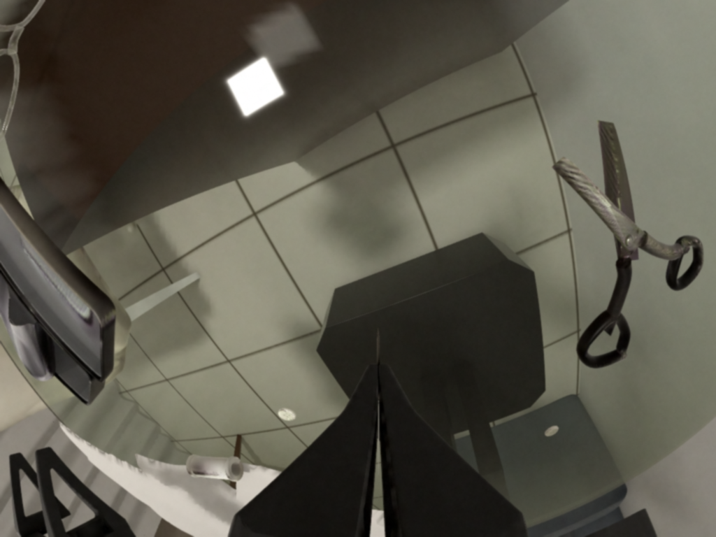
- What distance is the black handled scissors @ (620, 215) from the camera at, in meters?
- 0.108 m
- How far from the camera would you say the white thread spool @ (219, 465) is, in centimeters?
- 19.4 cm
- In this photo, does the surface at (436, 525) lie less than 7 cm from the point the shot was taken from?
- yes
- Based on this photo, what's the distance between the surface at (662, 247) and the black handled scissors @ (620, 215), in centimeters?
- 4.1 cm
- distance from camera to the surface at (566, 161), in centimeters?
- 10.4 cm
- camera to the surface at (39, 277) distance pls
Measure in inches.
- 5.2 in
